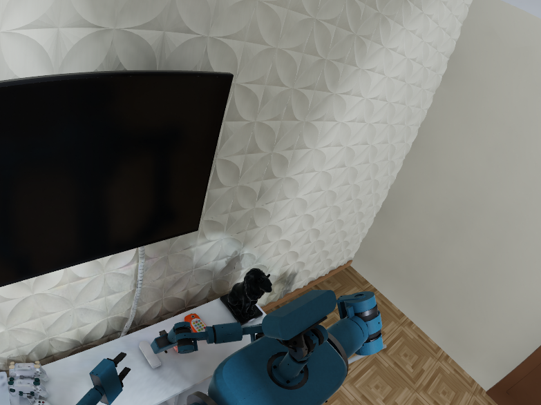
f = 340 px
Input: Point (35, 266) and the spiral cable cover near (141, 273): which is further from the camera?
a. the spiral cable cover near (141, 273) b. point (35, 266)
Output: a
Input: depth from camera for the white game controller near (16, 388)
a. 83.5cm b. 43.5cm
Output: a
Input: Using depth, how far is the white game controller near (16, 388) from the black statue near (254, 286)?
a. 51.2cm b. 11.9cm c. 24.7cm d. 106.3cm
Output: d
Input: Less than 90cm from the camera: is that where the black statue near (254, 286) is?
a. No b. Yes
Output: a
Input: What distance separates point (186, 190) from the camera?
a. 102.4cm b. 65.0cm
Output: a
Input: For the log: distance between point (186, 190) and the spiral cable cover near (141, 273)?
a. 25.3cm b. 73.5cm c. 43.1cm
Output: c
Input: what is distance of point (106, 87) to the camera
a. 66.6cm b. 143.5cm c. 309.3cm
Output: a
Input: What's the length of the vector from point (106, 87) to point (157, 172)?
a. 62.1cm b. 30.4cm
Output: b
